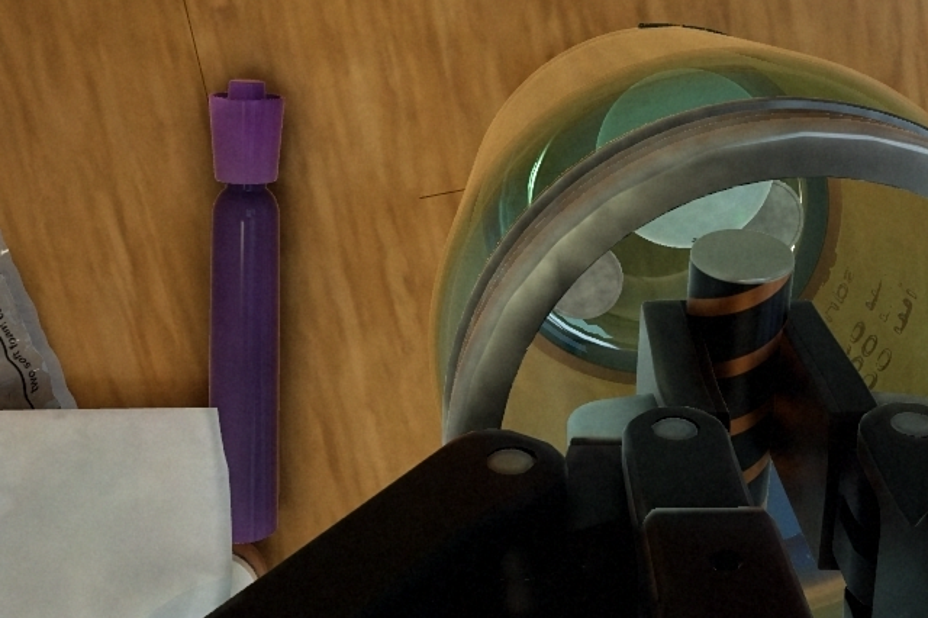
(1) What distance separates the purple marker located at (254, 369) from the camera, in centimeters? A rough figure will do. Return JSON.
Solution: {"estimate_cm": 29}
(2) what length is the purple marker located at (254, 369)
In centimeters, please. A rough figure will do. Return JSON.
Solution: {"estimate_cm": 10}
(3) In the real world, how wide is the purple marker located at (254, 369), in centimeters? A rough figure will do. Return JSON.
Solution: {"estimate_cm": 2}
